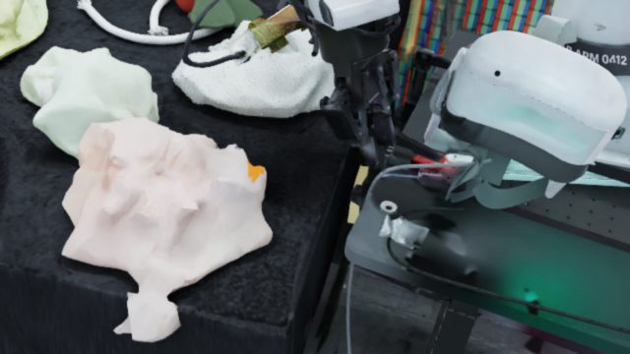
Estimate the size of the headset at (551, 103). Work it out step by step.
Physical span ~ 21.1 cm
Edge pixels: (433, 148), (616, 79)
Span in pixels = sqrt((616 - 433)**2 + (148 - 79)**2) = 196 px
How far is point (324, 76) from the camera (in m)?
0.903
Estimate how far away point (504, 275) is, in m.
0.775
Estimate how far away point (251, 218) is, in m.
0.700
